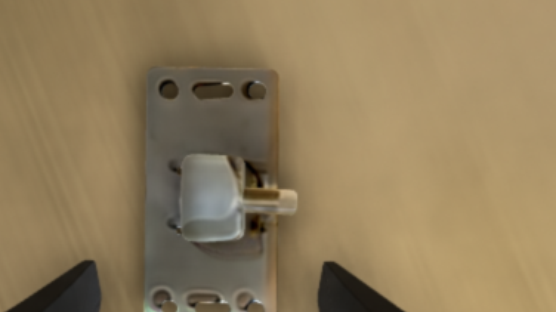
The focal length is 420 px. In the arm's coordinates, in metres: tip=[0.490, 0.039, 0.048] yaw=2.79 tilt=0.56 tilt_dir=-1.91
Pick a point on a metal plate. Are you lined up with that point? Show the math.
Metal plate: at (241, 231)
Where the gripper would land: (209, 274)
Gap right in the picture ≈ 0.008 m
Gap up in the picture ≈ 0.013 m
Picture right, in the arm's axes = (cos(yaw), sin(yaw)) = (cos(2.79), sin(2.79)) = (-0.939, 0.344)
Picture up, in the arm's axes = (-sin(yaw), cos(yaw)) = (-0.344, -0.939)
Move = gap right × picture right + gap up × picture up = 0.008 × (-0.939, 0.344) + 0.013 × (-0.344, -0.939) = (-0.012, -0.009) m
New position = tip + move = (0.490, 0.039) + (-0.012, -0.009) = (0.478, 0.030) m
Length of the move = √((-0.012)² + (-0.009)²) = 0.015 m
Lined up (within 0.02 m)? 0.015 < 0.02, so yes
